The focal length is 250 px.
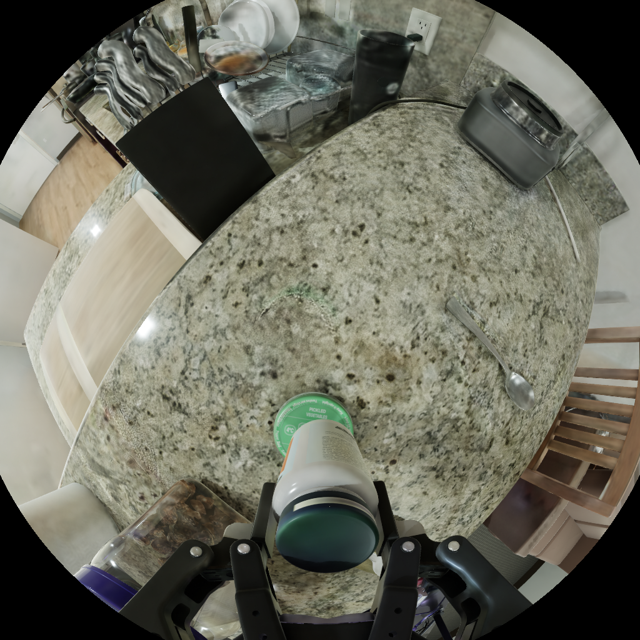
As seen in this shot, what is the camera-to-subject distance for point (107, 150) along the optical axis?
0.835 m

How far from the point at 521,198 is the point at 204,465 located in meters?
0.551

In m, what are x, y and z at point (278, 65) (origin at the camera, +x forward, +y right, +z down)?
(0.430, -0.122, -0.745)

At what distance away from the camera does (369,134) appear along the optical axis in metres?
0.259

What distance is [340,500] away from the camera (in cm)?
7.2

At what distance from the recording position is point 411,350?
8.76 inches

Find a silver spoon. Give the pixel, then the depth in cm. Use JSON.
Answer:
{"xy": [524, 398], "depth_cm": 20.6}

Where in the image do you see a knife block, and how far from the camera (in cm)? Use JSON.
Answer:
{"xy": [203, 144], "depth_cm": 20.7}

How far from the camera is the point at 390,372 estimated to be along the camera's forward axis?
22.0cm

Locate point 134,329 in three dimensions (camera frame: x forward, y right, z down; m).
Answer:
(0.222, -0.209, 0.010)

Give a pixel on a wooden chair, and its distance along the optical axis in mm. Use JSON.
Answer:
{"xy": [591, 372], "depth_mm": 373}

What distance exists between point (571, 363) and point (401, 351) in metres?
0.300

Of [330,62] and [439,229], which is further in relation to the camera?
[330,62]

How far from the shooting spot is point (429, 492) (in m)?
0.202

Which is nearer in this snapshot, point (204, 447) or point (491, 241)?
point (204, 447)

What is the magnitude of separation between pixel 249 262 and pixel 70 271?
20.16 inches

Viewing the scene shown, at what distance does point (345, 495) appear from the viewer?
7.7 cm

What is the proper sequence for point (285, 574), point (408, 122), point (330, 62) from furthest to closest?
1. point (330, 62)
2. point (408, 122)
3. point (285, 574)

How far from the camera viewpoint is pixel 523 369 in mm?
221

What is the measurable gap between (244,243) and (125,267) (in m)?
0.272
